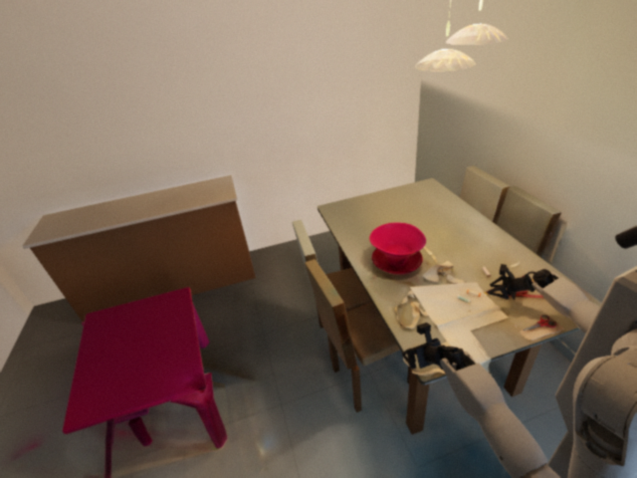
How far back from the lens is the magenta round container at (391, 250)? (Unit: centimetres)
186
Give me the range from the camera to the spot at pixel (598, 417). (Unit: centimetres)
62
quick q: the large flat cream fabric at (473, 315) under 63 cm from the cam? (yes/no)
No
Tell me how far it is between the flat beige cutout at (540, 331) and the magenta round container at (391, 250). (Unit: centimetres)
74
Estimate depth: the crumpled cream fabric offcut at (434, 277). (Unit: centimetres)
174
